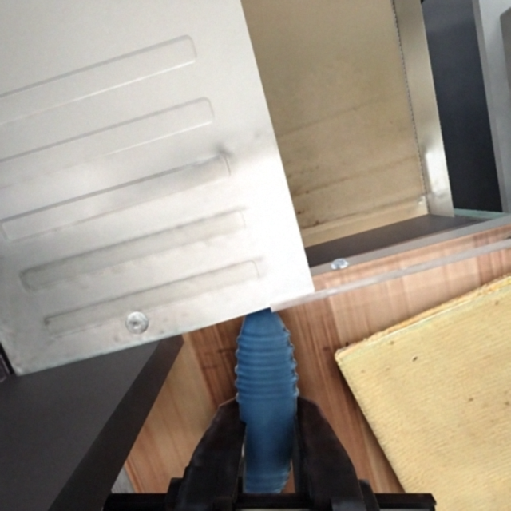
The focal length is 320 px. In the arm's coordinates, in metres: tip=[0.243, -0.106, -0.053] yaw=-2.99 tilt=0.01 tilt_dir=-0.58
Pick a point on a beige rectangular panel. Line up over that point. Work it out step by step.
Beige rectangular panel: at (432, 168)
Spot straight below the gripper: (265, 408)
Error right in the image ≈ 0.101 m
Error up in the image ≈ 0.107 m
Image right, in the arm's axes = (cos(yaw), sin(yaw)) = (cos(-2.99), sin(-2.99)) = (-0.989, -0.151)
Image up, in the arm's axes = (-sin(yaw), cos(yaw)) = (0.151, -0.989)
Move = error right × image right + error up × image up = 0.101 × (-0.989, -0.151) + 0.107 × (0.151, -0.989) = (-0.084, -0.121) m
Goal = tip + move = (0.243, -0.106) + (-0.084, -0.121) = (0.159, -0.227) m
Distance to move = √((-0.084)² + (-0.121)²) = 0.147 m
Lined up before moving (within 0.02 m)? 0.147 ≥ 0.02, so no
